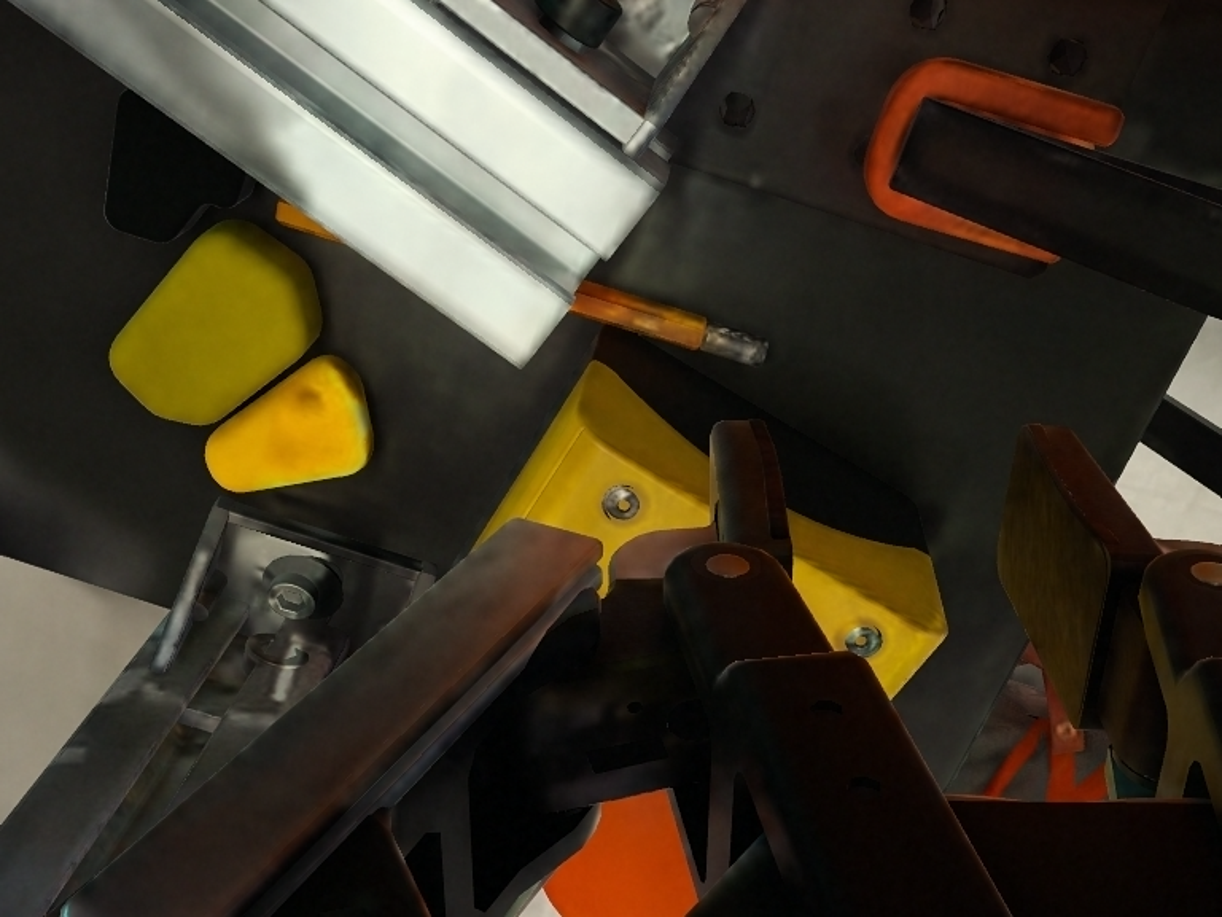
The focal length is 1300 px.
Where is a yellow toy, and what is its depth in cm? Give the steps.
Pixel: (269, 437)
Opposite edges: (210, 436), (367, 410)
Span in the image = sqrt((367 - 210)^2 + (436 - 410)^2) = 159 px
True span ≈ 3.4 cm
Depth = focal length * true span / span in the image = 1300 * 3.4 / 159 = 27.8 cm
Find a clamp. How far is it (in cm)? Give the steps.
Pixel: (1020, 131)
Opposite edges: (1036, 259), (1086, 97)
Span in the image = sqrt((1086 - 1036)^2 + (259 - 97)^2) = 170 px
True span ≈ 2.8 cm
Depth = focal length * true span / span in the image = 1300 * 2.8 / 170 = 21.4 cm
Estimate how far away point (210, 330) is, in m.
0.26
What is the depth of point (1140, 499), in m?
1.08
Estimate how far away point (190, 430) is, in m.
0.28
